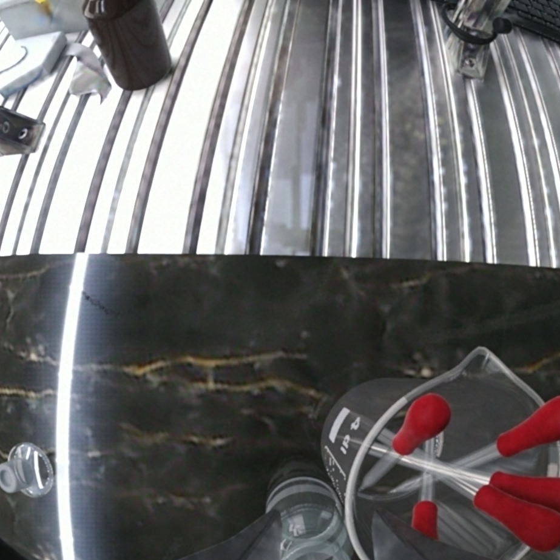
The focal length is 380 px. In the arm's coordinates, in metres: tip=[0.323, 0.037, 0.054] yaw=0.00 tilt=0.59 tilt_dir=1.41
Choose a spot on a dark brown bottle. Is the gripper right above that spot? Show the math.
Dark brown bottle: pixel (141, 28)
Where the gripper would land: (305, 452)
Offset right in the image ≈ -0.118 m
Offset up in the image ≈ 0.261 m
Image right, in the arm's axes = (cos(yaw), sin(yaw)) = (cos(0.00), sin(0.00)) = (1.000, 0.000)
Image up, in the arm's axes = (-sin(yaw), cos(yaw)) = (0.000, 1.000)
Move = offset right * image right + offset up * image up = -0.118 * (1.000, 0.000) + 0.261 * (0.000, 1.000) = (-0.118, 0.261) m
New position = tip + move = (0.323, 0.037) + (-0.118, 0.261) = (0.205, 0.298) m
Distance to move = sqrt((-0.118)^2 + 0.261^2) = 0.286 m
Lined up (within 0.02 m)? 0.286 >= 0.02, so no
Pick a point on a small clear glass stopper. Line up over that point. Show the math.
Small clear glass stopper: pixel (34, 474)
Where the gripper would land: (305, 452)
Offset right in the image ≈ -0.177 m
Offset up in the image ≈ -0.028 m
Image right, in the arm's axes = (cos(yaw), sin(yaw)) = (cos(0.00), sin(0.00)) = (1.000, 0.000)
Image up, in the arm's axes = (-sin(yaw), cos(yaw)) = (0.000, 1.000)
Move = offset right * image right + offset up * image up = -0.177 * (1.000, 0.000) + (-0.028) * (0.000, 1.000) = (-0.177, -0.028) m
New position = tip + move = (0.323, 0.037) + (-0.177, -0.028) = (0.146, 0.009) m
Distance to move = sqrt((-0.177)^2 + (-0.028)^2) = 0.179 m
Lined up to begin with (within 0.02 m)? 0.179 >= 0.02, so no
